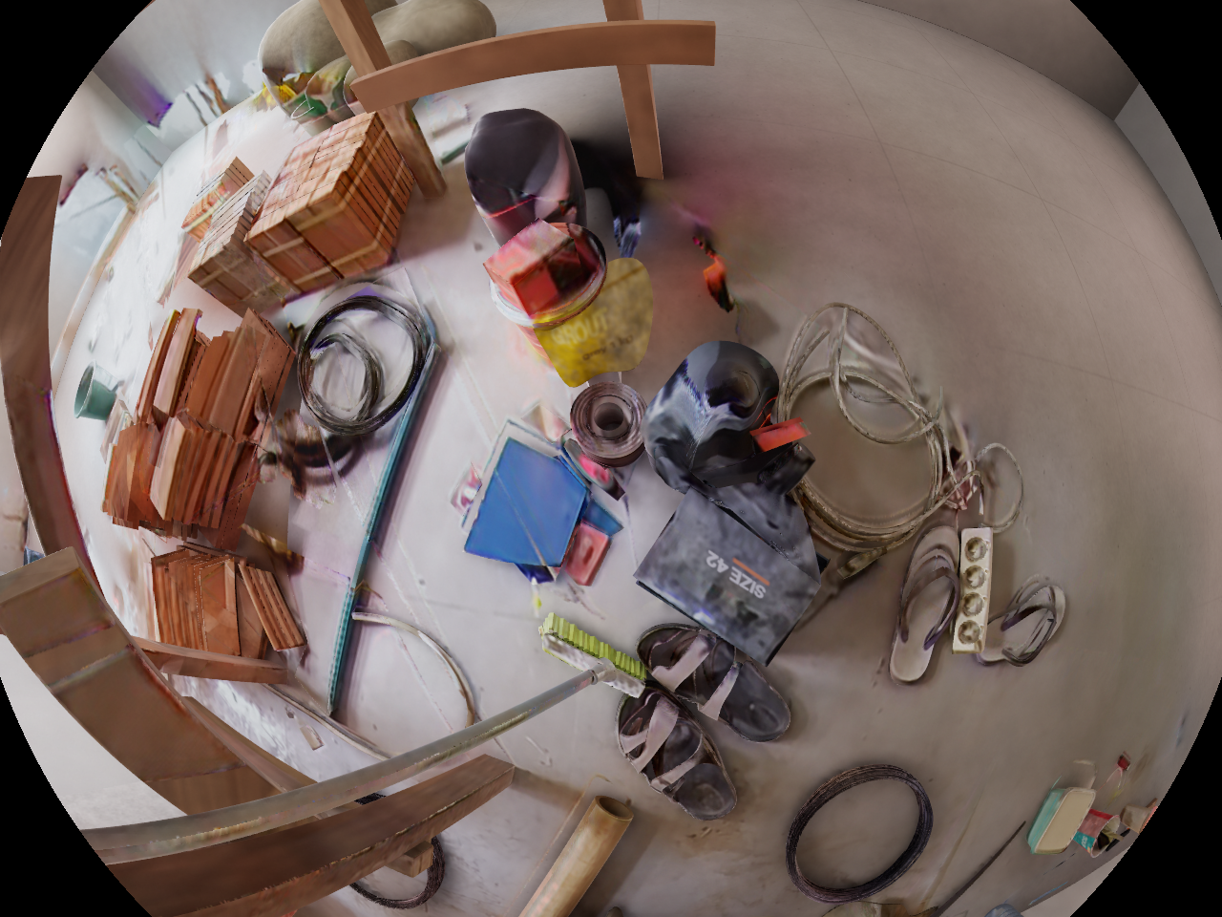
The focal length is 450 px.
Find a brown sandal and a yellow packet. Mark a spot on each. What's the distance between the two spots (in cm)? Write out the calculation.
Brown sandal: at (666, 735), depth ≈ 52.5 cm
Yellow packet: at (617, 313), depth ≈ 57.8 cm
Offset in the image plane ≈ 57.4 cm
Depth offset = 57.8 - 52.5 = 5.3 cm
Total distance = √(offset in the image plane² + depth offset²) = √(57.4² + 5.3²) = 57.6 cm
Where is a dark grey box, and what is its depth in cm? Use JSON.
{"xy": [750, 601], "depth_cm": 50.1}
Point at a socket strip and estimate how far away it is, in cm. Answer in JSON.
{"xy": [979, 573], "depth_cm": 52.9}
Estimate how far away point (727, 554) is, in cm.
51.2
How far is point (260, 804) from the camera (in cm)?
13.8
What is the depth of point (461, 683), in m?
0.611
